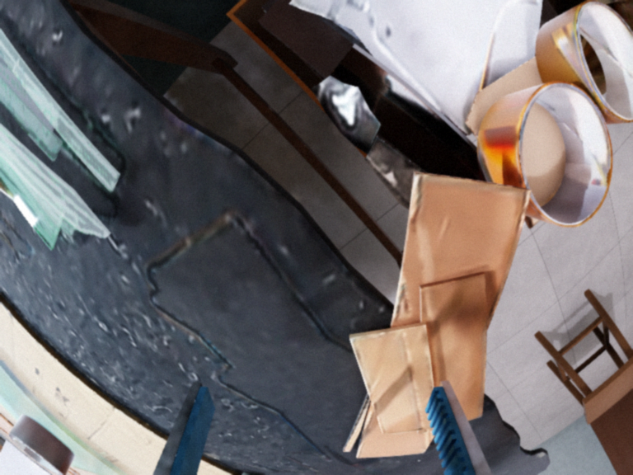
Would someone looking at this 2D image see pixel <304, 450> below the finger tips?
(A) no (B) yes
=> (B)
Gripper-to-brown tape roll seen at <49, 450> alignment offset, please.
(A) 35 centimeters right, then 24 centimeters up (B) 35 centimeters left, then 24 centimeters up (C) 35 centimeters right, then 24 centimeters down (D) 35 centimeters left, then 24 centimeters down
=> (D)
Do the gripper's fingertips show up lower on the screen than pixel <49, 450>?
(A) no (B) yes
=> (A)
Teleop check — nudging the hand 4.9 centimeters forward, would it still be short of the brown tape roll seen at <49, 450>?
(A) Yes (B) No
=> (B)
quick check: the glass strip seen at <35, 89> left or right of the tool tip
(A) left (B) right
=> (A)
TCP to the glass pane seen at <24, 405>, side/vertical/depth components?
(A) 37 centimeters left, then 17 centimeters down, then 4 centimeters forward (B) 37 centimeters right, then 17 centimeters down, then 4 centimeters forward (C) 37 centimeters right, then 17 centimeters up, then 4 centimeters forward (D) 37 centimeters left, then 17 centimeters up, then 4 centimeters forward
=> (A)
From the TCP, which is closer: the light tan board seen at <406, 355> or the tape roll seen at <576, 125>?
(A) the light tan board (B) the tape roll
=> (A)
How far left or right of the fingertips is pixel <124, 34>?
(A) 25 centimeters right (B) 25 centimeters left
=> (B)
